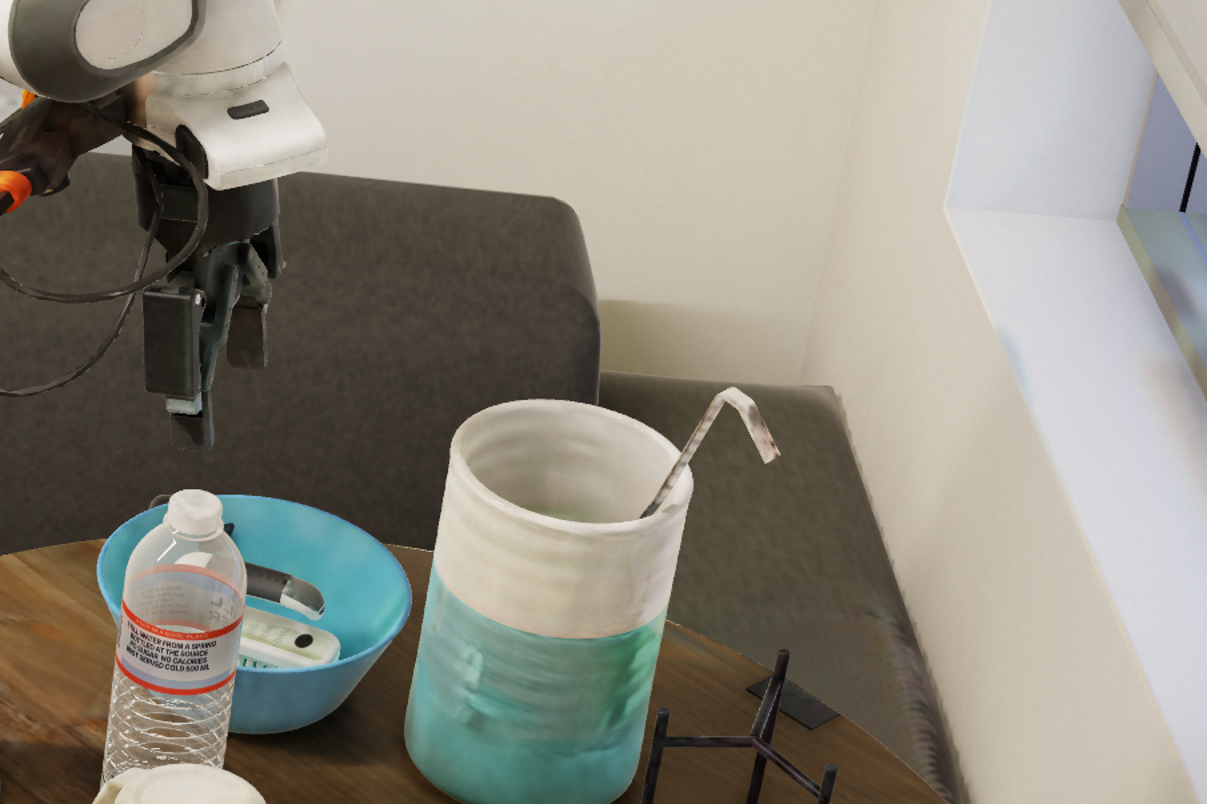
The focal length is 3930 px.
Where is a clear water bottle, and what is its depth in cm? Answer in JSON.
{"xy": [171, 626], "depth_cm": 200.0}
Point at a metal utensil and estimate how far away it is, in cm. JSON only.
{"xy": [751, 419], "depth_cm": 200.5}
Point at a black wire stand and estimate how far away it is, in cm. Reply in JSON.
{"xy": [771, 706], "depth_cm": 210.0}
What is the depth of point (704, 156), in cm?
365.8
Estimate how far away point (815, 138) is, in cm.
366.0
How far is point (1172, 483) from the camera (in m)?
2.961
